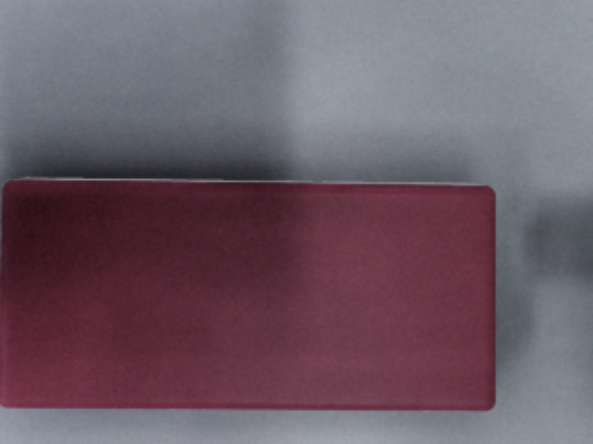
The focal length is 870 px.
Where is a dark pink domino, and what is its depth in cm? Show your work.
Location: (91, 283)
Edge pixels: (0, 292), (495, 297)
Apparent size = sqrt((495 - 0)^2 + (297 - 292)^2) = 495 px
Real size: about 4.2 cm
Depth = focal length * real size / apparent size = 870 * 4.2 / 495 = 7.4 cm
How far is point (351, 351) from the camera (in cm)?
7.4
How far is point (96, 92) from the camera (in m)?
0.082
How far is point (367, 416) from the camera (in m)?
0.081
